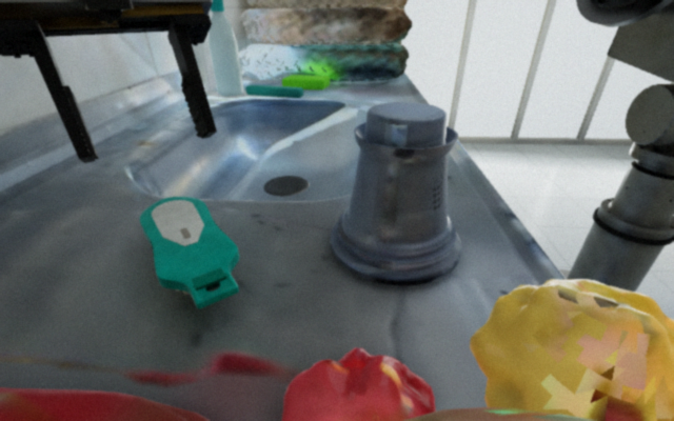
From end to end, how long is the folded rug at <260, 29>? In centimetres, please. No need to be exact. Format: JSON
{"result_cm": 47}
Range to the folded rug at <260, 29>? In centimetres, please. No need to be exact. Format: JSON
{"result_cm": 94}
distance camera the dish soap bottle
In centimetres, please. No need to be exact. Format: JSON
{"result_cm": 75}
